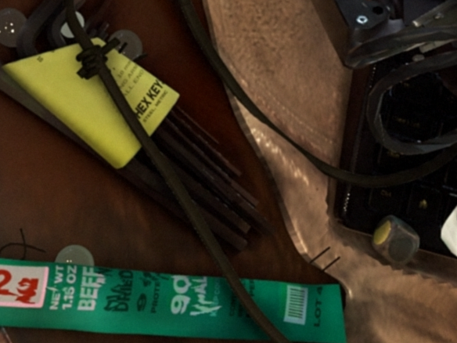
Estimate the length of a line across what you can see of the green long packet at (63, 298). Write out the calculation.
Physical size ≈ 3.2 cm
Endpoints: (61, 328), (67, 263)
Apparent size = √((67 - 61)² + (328 - 263)²) = 65 px
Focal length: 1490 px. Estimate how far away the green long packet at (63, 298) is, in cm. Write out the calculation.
Depth = focal length × physical size / apparent size = 1490 × 3.2 / 65 = 73.4 cm
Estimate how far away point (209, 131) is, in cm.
77.2
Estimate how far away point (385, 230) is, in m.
0.780
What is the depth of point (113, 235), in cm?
73.9
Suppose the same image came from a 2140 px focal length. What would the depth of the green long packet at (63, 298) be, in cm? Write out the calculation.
Depth = focal length × physical size / apparent size = 2140 × 3.2 / 65 = 105.4 cm
